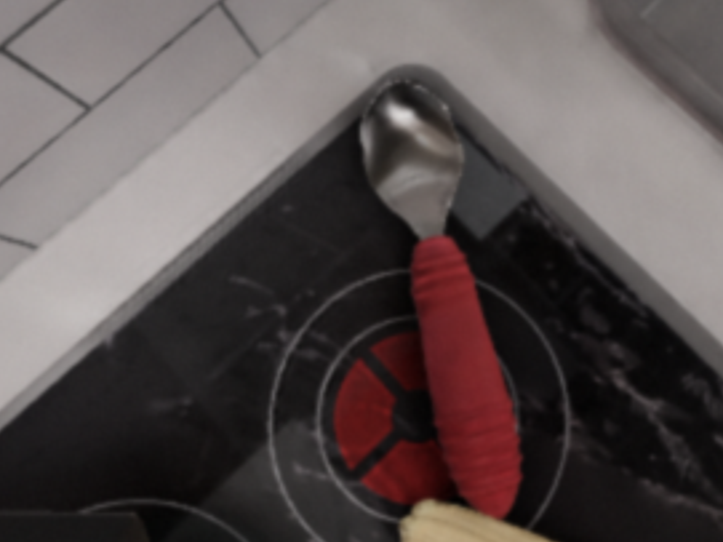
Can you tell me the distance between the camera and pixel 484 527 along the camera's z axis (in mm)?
194

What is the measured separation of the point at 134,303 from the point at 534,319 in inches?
5.05

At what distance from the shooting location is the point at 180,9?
0.202 meters

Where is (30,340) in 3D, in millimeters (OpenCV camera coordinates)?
(-106, 22, 243)

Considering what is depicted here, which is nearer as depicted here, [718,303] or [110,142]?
[718,303]

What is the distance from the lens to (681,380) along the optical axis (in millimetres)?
195

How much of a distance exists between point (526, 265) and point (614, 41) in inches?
3.31

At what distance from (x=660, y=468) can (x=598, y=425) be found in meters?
0.021

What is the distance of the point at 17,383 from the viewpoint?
9.48 inches

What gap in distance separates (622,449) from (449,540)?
0.186 feet

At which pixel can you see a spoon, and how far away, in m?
(430, 156), 0.220 m

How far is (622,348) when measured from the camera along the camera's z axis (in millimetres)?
200

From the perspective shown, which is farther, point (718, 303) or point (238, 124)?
point (238, 124)

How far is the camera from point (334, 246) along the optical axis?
223 mm

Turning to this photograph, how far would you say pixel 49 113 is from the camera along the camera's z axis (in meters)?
0.202

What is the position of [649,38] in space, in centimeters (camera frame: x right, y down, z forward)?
(9.7, -7.8, 21.2)

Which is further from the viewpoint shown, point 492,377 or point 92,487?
point 92,487

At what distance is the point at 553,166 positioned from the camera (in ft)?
0.713
